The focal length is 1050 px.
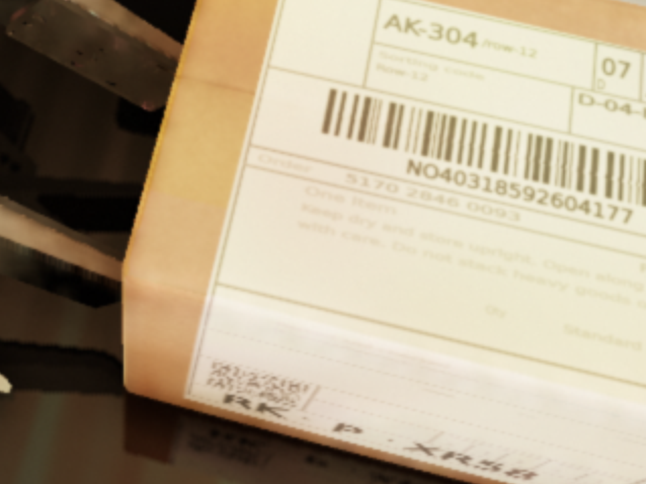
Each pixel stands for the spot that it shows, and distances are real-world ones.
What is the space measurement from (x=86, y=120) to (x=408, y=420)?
12.6 cm

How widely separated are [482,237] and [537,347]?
22mm

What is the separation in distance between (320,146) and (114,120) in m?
0.111

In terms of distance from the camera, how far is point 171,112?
0.201 metres

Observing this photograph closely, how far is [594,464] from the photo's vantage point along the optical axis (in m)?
0.237

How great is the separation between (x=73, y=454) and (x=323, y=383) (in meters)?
0.077

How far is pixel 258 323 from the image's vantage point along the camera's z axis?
0.195 meters

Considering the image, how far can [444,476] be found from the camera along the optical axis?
27.8cm

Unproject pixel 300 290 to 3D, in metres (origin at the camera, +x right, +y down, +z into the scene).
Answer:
(-0.004, 0.009, 0.193)

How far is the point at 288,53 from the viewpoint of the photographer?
21.0 cm

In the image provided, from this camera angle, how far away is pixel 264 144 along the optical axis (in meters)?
0.202

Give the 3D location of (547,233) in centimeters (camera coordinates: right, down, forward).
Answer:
(4.1, -0.2, 20.5)

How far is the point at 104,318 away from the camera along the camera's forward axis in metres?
0.276

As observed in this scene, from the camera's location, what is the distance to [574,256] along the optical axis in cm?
20.4
